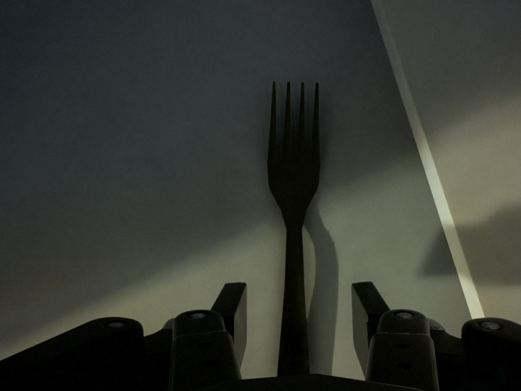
### What horizontal-and-vertical displacement aligns the gripper with the surface at 7,336?
Move the gripper 12.2 cm left and 2.5 cm down.

### How far ahead along the tool axis is the dark utensil near 300,182 from the TCP?
Approx. 8.4 cm.

### gap between jaw tips and the surface at 120,262?
Distance is 10.1 cm.

### Is the surface at 21,291 positioned to the left or right of the gripper in this frame?
Left!

### If the hand keeps moving straight where it points, how far until the fingertips are level with the surface at 7,336?
4.3 cm from the fingertips.

### For a straight-on approach to the dark utensil near 300,182, what lateral and vertical repositioning does the gripper need first?
Move the gripper 0.1 cm right and 3.6 cm up.

### In gripper-forward terms, how far away is the surface at 21,291 from the tips?
The surface at 21,291 is 5.3 cm ahead.

